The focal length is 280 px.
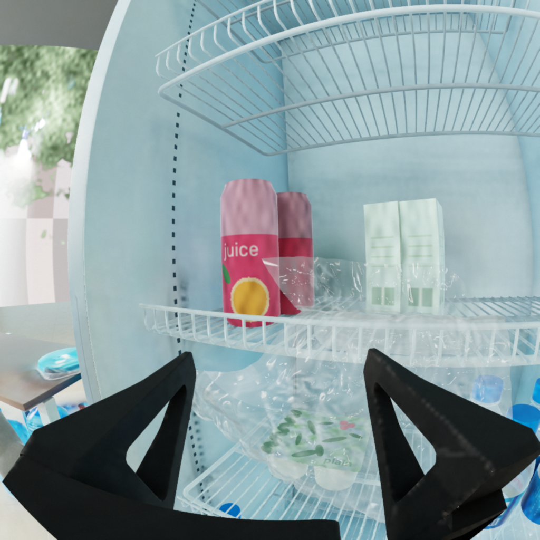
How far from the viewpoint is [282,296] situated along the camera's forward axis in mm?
289

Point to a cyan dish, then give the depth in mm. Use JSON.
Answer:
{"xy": [62, 364], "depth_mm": 722}

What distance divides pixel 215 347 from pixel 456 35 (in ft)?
2.758

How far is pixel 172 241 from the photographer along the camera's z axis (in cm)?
31.0

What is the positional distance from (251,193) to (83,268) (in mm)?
166

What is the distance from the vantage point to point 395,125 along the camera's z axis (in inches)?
19.31

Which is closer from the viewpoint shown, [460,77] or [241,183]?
[241,183]

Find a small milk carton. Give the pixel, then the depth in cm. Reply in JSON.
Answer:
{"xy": [387, 237], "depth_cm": 22.0}

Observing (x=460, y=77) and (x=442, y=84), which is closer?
(x=442, y=84)

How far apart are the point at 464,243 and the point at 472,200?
0.290 feet

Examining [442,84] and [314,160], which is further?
[314,160]

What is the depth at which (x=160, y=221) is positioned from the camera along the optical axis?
0.292 meters

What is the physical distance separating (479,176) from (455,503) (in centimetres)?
58.0

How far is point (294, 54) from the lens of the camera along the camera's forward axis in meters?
0.435

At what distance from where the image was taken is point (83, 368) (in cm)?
22.9

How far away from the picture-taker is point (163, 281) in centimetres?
29.7

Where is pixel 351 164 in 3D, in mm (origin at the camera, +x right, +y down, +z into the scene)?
(171, -222, 541)

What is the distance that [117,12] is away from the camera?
0.213m

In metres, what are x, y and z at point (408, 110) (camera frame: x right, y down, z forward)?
(0.292, -0.336, 0.473)
